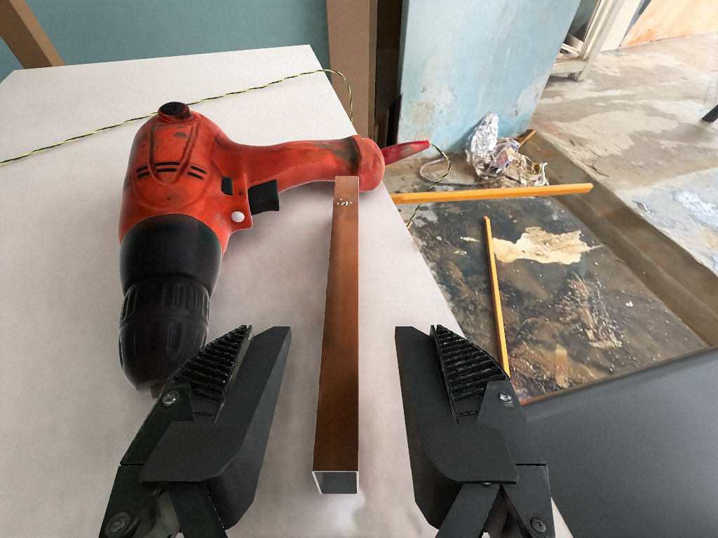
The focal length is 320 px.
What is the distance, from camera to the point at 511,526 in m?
0.088

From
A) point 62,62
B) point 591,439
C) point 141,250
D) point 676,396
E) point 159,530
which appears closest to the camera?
point 159,530

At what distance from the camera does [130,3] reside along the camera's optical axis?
3.052 ft

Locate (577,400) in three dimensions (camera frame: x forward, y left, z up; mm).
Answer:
(467, -318, -192)

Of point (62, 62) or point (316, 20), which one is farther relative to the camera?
point (316, 20)

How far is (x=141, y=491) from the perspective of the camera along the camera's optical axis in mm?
89

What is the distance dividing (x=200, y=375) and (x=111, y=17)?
1.323m

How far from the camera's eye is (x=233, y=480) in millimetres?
98

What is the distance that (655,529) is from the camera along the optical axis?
371mm

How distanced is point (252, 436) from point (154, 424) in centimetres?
3.2

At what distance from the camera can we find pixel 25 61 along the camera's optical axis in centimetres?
72.2

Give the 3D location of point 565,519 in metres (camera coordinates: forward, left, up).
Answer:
(0.376, -0.243, -0.295)

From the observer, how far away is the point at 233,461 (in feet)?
0.316

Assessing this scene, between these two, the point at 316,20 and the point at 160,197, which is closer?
the point at 160,197

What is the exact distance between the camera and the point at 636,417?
0.448 metres

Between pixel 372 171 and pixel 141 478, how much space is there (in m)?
0.248

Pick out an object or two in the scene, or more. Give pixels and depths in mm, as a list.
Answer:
- long thin yellow strip (505, 362): 747 mm
- red black drill (173, 270): 177 mm
- long copper-brown bar (335, 442): 132 mm
- crumpled foil (484, 136): 1199 mm

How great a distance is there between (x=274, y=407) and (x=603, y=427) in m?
0.504
